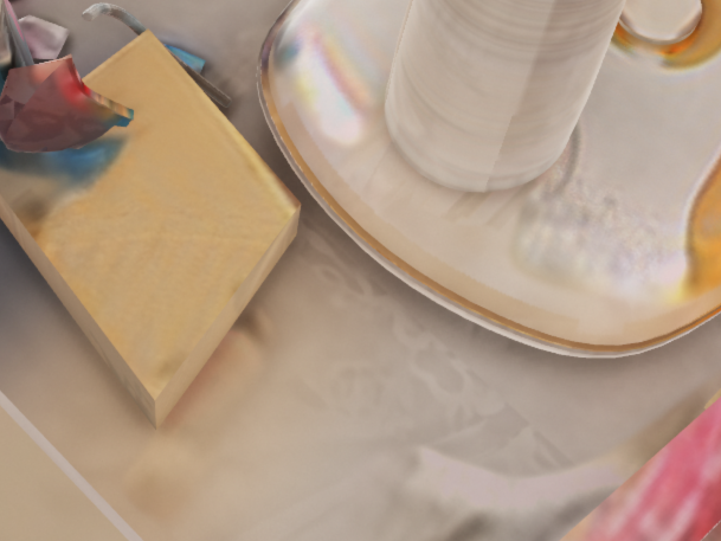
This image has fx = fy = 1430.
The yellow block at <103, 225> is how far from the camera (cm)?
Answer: 55.9 centimeters
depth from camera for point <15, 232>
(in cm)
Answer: 57.9 centimeters
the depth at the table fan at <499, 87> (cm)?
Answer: 50.0 centimeters
